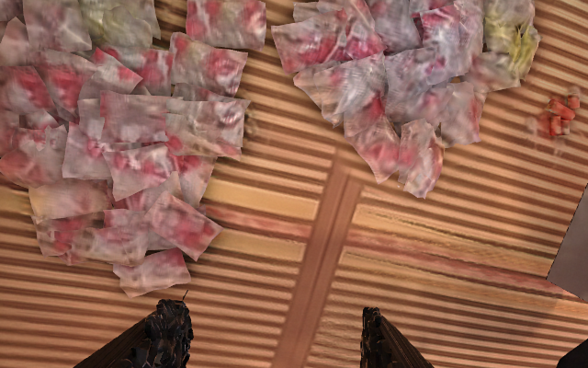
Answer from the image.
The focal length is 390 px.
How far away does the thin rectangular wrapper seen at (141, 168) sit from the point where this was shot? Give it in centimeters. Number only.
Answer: 22.1
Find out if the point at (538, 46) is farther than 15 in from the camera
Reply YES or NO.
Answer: NO
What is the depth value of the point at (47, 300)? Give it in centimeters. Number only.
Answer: 25.1
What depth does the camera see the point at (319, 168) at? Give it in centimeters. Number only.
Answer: 26.1
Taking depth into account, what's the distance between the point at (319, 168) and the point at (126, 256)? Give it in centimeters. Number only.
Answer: 13.3
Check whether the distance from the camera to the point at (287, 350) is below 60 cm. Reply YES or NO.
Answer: YES
